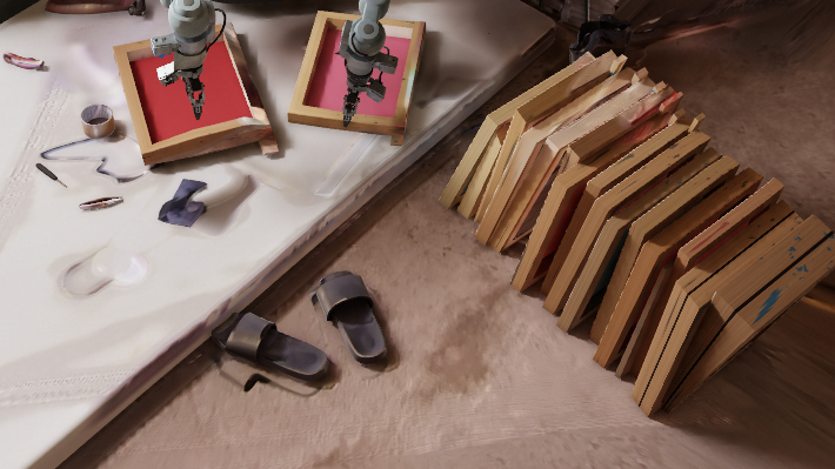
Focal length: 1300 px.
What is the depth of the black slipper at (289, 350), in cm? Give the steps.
True size ≈ 28.5 cm
Edge pixels: (217, 326), (328, 363)
Size in pixels = √((328 - 217)² + (363 - 326)²) = 117 px
Distance from the camera = focal length × true size / size in pixels = 1300 × 28.5 / 117 = 316.7 cm
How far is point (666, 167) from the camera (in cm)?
280.9
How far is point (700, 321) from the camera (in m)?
2.649
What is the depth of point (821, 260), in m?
2.634
